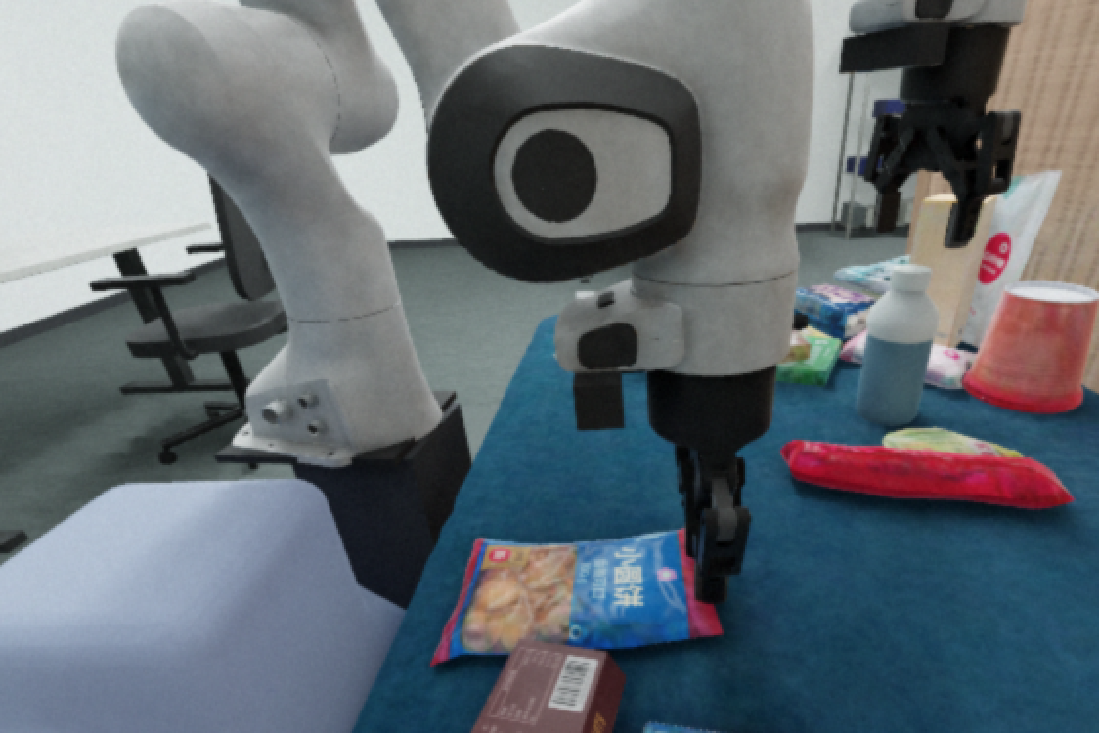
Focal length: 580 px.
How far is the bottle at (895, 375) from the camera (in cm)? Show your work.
True size ≈ 13.9 cm
Edge pixels: (889, 425), (907, 291)
Size in the image = sqrt((907 - 889)^2 + (425 - 291)^2) = 135 px
Distance from the camera = focal length * true size / size in the image = 580 * 13.9 / 135 = 59.7 cm
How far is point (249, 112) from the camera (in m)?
0.429
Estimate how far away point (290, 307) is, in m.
0.560
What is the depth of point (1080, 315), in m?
0.592
